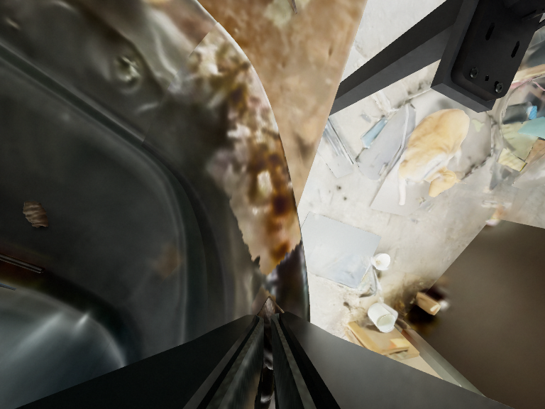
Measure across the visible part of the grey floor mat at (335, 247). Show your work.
True size ≈ 40.7 cm
Endpoints: (325, 278), (344, 223)
Size in pixels = √((344 − 325)² + (278 − 223)²) = 58 px
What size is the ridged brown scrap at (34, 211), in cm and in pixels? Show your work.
True size ≈ 1.5 cm
Endpoints: (32, 200), (37, 227)
Size in pixels = √((37 − 32)² + (227 − 200)²) = 27 px
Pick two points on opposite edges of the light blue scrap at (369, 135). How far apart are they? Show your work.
True size ≈ 19.3 cm
Endpoints: (362, 146), (381, 119)
Size in pixels = √((381 − 362)² + (146 − 119)²) = 33 px
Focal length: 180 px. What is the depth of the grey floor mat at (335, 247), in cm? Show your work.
Distance from the camera = focal length × true size ÷ size in pixels = 180 × 40.7 ÷ 58 = 126.3 cm
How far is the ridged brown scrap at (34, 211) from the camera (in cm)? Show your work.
Distance from the camera = focal length × true size ÷ size in pixels = 180 × 1.5 ÷ 27 = 10.0 cm
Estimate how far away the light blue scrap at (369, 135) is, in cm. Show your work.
Distance from the camera = focal length × true size ÷ size in pixels = 180 × 19.3 ÷ 33 = 105.3 cm
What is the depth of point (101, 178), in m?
0.094
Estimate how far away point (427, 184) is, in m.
1.210
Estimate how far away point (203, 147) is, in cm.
7.7
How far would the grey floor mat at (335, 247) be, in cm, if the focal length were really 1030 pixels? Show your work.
Distance from the camera = focal length × true size ÷ size in pixels = 1030 × 40.7 ÷ 58 = 722.8 cm
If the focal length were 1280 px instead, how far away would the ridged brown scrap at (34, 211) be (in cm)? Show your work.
Distance from the camera = focal length × true size ÷ size in pixels = 1280 × 1.5 ÷ 27 = 71.1 cm
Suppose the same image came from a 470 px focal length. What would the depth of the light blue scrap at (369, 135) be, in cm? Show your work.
Distance from the camera = focal length × true size ÷ size in pixels = 470 × 19.3 ÷ 33 = 274.9 cm
